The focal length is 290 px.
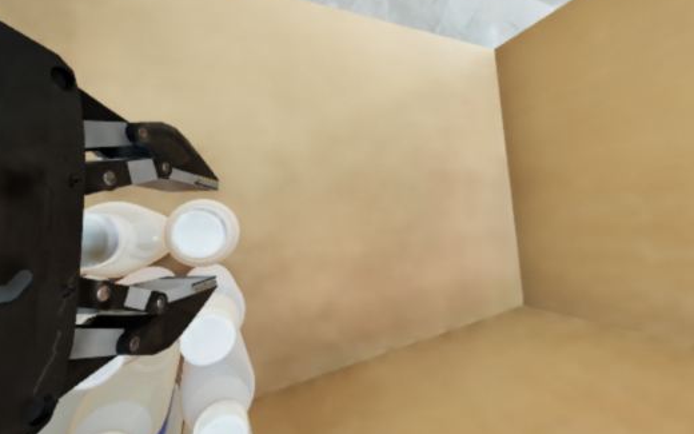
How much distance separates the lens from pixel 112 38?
0.341 m

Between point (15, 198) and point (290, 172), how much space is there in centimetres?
37.1

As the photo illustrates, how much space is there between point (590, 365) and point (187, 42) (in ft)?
2.194

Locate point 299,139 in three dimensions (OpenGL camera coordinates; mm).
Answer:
(-69, 115, -431)

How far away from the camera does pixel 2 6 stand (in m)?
0.303

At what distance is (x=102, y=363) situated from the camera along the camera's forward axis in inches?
3.81

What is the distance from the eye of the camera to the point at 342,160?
0.459m

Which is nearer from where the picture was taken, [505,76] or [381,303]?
[381,303]

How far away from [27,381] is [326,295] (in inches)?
15.35

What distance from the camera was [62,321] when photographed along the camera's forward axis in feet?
0.217

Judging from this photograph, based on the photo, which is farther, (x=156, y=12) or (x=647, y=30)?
(x=647, y=30)

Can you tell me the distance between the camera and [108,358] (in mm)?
99

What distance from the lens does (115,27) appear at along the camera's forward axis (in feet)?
1.122

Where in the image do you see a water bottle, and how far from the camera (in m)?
(216,402), 0.205 m

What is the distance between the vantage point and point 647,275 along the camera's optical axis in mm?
439

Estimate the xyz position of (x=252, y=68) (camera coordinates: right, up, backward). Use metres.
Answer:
(-0.131, 0.209, -0.406)

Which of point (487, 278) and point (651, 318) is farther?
point (487, 278)

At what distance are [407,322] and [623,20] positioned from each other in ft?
1.907
